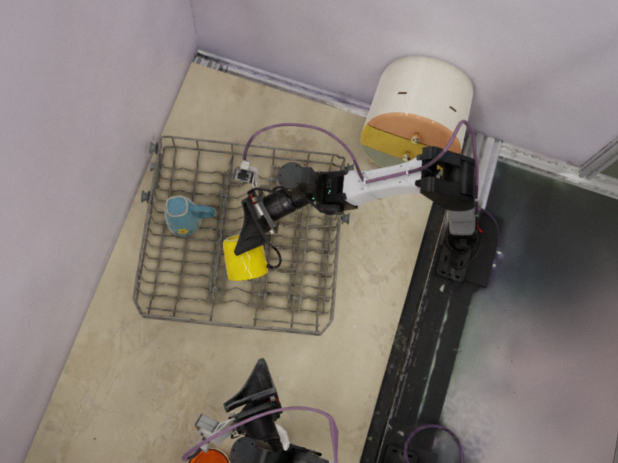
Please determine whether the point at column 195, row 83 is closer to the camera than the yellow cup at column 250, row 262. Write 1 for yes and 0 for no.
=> 0
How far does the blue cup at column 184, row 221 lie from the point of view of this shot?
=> Roughly 1.52 m from the viewpoint.
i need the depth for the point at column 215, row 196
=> The point at column 215, row 196 sits about 1.64 m away.
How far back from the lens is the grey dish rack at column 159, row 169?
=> 1.58 m, roughly.
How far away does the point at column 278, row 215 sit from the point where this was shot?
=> It's about 1.41 m away.
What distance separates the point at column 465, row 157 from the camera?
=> 1.28 m.
